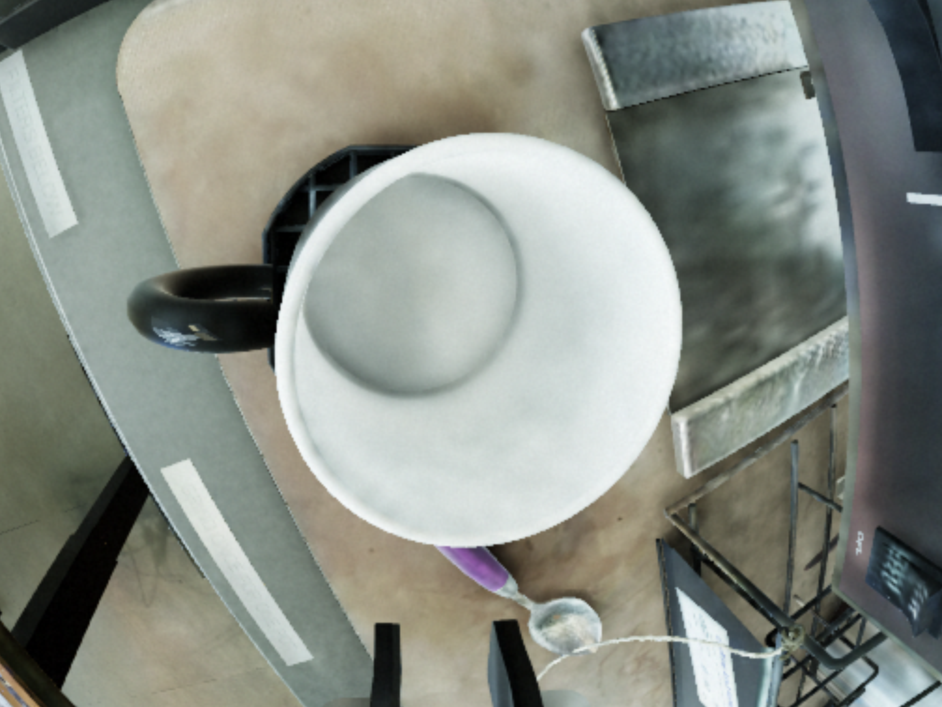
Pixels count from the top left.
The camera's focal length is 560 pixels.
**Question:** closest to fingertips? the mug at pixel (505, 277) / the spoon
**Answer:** The mug.

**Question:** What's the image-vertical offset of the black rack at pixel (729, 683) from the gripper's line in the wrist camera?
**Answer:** 10.4 centimetres down.

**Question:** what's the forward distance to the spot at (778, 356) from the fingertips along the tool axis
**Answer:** 11.8 centimetres.

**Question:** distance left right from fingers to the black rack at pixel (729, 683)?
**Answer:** 15.3 centimetres to the right.

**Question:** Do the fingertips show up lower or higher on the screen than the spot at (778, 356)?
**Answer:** Lower.

